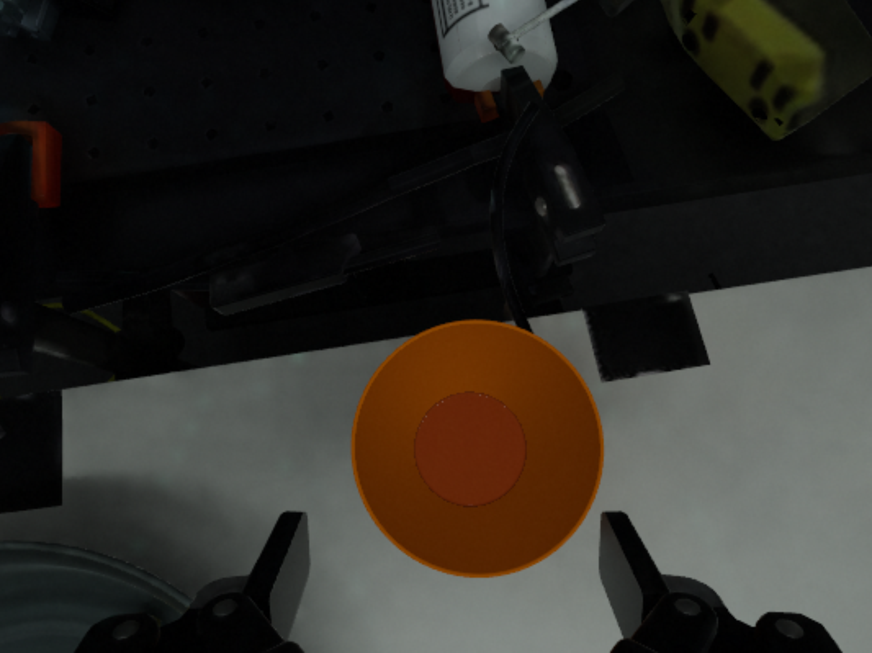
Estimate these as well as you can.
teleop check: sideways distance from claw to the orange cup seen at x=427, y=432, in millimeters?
10 mm left
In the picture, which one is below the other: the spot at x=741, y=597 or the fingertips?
The spot at x=741, y=597
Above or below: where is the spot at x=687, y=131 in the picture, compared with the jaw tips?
Above
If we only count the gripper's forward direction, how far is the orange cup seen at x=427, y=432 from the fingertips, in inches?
2.9 in
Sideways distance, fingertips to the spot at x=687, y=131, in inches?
4.2 in right
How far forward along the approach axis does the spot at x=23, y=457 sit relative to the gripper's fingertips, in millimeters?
73 mm
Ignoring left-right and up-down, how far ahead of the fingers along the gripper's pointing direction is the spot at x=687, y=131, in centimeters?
11.0 cm
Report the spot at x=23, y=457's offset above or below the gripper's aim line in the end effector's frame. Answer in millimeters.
16 mm down
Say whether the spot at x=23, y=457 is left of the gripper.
Yep
